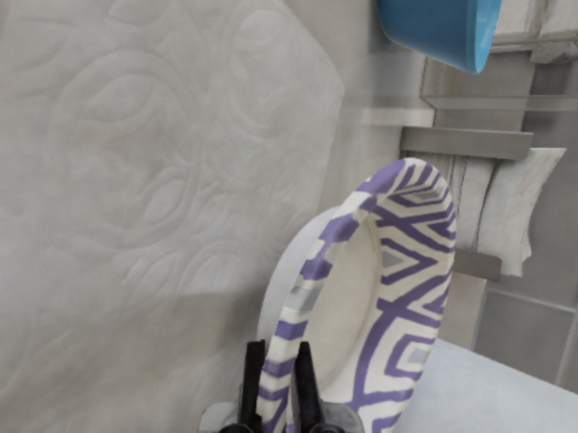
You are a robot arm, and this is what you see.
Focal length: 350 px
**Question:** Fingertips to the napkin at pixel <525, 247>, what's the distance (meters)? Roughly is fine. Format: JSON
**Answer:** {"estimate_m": 0.40}

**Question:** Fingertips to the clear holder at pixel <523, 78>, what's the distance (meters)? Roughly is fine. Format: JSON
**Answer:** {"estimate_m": 0.38}

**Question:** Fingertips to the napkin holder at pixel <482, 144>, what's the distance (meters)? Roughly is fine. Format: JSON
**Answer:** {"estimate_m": 0.30}

